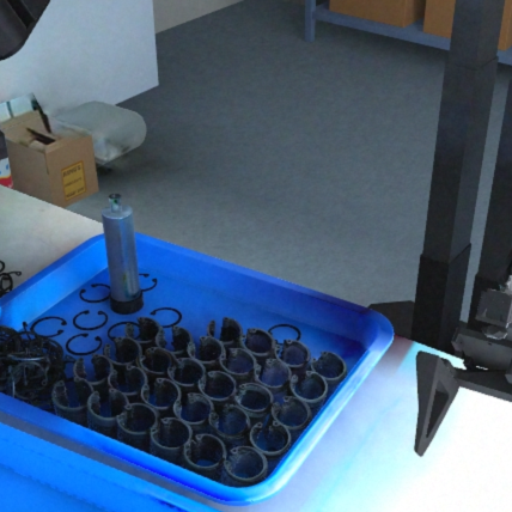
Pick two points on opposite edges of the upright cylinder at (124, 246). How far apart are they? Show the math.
Physical size: about 3.2 cm
Edge pixels: (105, 249), (136, 245)
Apparent size = sqrt((136 - 105)^2 + (249 - 245)^2) = 31 px
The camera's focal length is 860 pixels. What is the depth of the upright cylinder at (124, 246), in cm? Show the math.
Depth = focal length * physical size / apparent size = 860 * 3.2 / 31 = 88.8 cm
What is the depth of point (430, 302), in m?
1.366
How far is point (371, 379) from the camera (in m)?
0.883
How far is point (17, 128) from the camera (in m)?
2.546
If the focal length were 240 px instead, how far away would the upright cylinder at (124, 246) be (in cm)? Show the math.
Depth = focal length * physical size / apparent size = 240 * 3.2 / 31 = 24.8 cm
